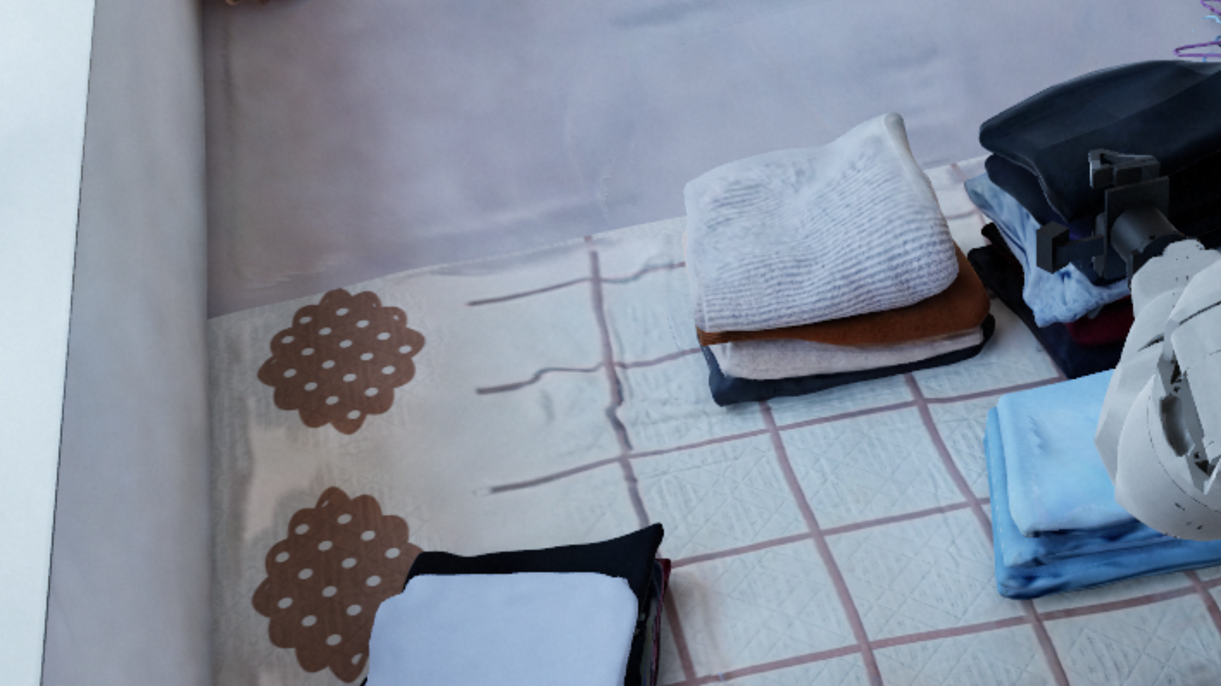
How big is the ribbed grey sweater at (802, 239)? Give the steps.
Real size ≈ 28.1 cm
Edges: (688, 275), (936, 197)
Apparent size = √((936 - 688)² + (275 - 197)²) = 260 px
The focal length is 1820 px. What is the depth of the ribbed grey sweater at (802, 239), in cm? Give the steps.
Depth = focal length · real size / apparent size = 1820 · 28.1 / 260 = 196.7 cm
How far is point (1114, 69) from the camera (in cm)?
204.3
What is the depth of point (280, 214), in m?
2.439
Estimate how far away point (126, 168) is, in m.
1.963
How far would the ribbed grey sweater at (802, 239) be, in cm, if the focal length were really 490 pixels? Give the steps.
Depth = focal length · real size / apparent size = 490 · 28.1 / 260 = 53.0 cm
